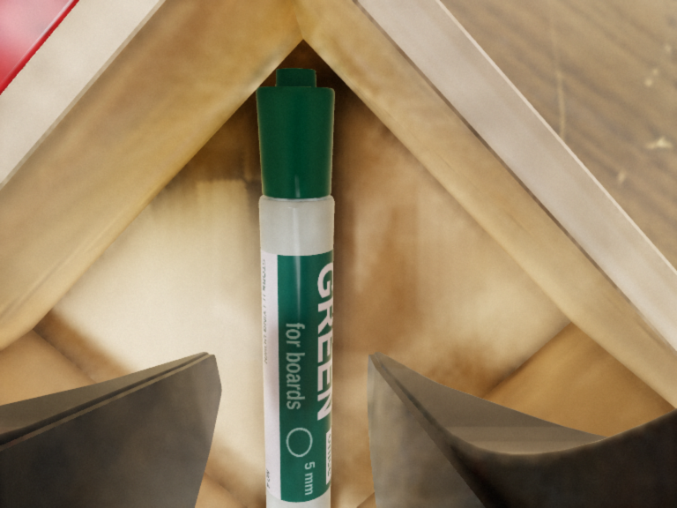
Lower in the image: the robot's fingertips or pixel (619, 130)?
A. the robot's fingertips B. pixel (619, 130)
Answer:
A. the robot's fingertips
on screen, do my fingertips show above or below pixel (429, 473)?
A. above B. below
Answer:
A. above
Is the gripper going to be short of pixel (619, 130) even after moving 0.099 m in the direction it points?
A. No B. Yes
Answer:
A. No
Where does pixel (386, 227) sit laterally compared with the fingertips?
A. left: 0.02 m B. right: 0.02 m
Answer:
B. right: 0.02 m
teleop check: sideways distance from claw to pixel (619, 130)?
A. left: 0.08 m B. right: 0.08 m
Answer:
B. right: 0.08 m
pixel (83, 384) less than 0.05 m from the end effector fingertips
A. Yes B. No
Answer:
B. No
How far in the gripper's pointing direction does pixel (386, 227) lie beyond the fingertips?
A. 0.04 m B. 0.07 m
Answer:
A. 0.04 m
